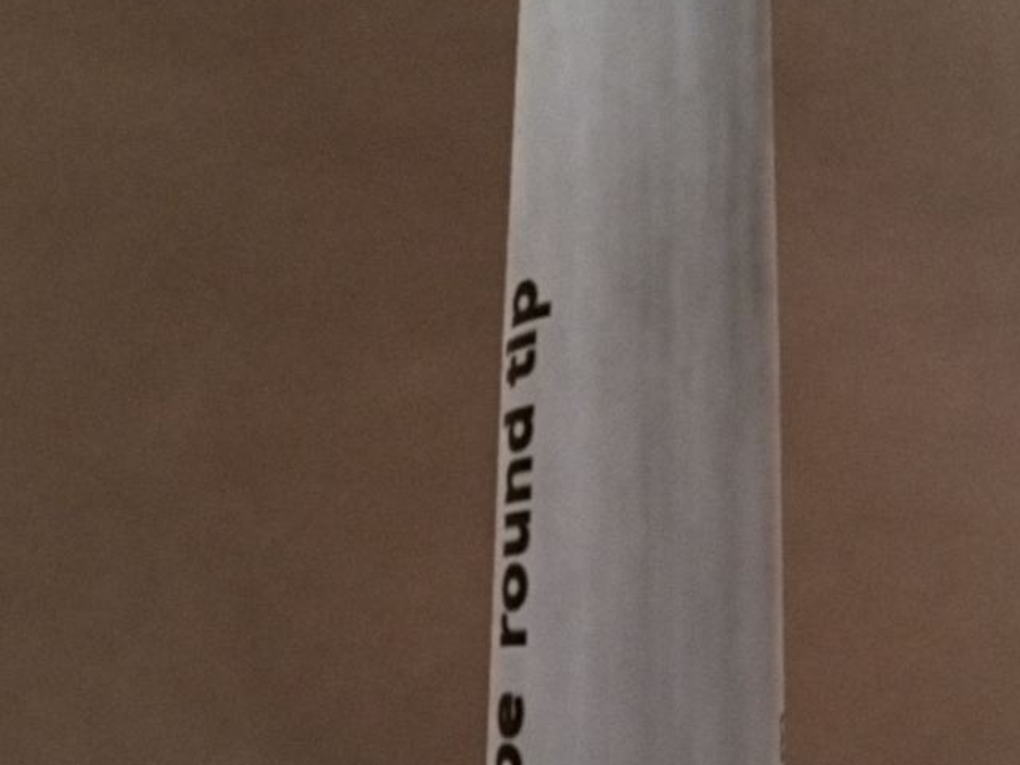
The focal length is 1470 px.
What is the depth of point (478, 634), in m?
0.228
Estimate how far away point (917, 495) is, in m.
0.232
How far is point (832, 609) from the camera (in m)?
0.228
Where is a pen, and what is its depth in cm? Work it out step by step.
Position in the image: (656, 454)
Edge pixels: (498, 491), (780, 491)
Span in pixels = 780 - 498 = 282 px
Real span ≈ 1.4 cm
Distance from the camera = focal length × real span / span in pixels = 1470 × 1.4 / 282 = 7.3 cm
